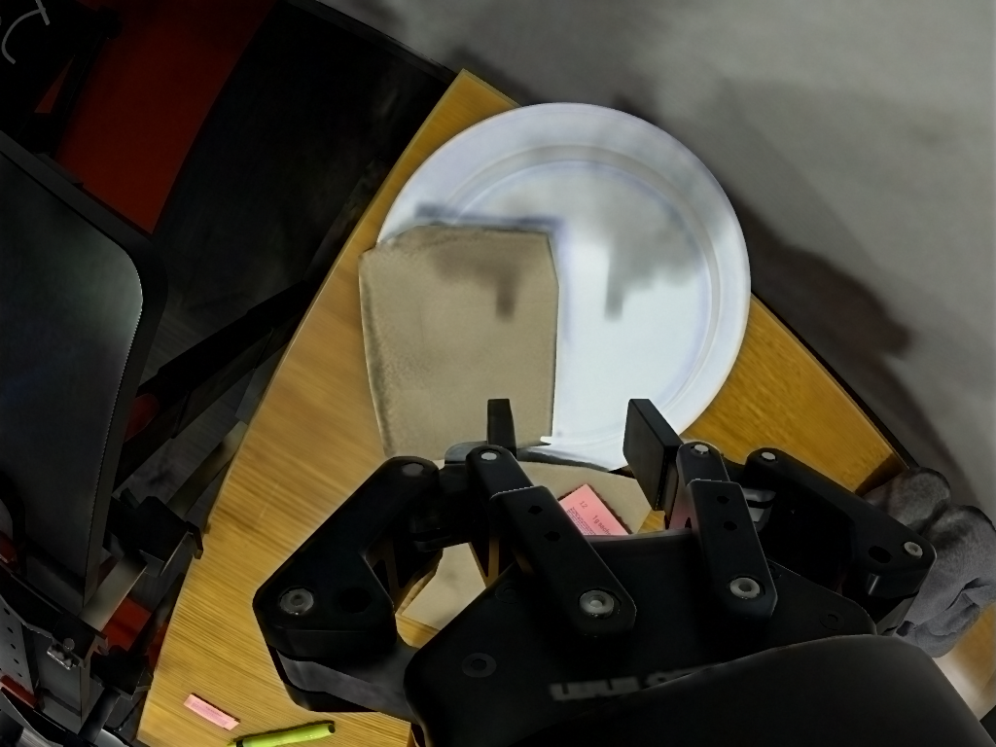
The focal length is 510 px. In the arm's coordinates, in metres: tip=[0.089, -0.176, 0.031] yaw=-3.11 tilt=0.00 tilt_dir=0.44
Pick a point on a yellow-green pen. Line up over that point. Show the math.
Yellow-green pen: pixel (302, 733)
Where the gripper would land: (544, 361)
Offset right in the image ≈ -0.186 m
Offset up in the image ≈ -0.348 m
Image right, in the arm's axes = (cos(yaw), sin(yaw)) = (cos(-3.11), sin(-3.11)) = (-1.000, -0.032)
Image up, in the arm's axes = (-sin(yaw), cos(yaw)) = (0.032, -1.000)
Move = offset right × image right + offset up × image up = -0.186 × (-1.000, -0.032) + (-0.348) × (0.032, -1.000) = (0.175, 0.354) m
New position = tip + move = (0.089, -0.176) + (0.175, 0.354) = (0.264, 0.178) m
Length of the move = √(0.175² + 0.354²) = 0.395 m
Lined up to begin with (within 0.02 m)? 0.395 ≥ 0.02, so no
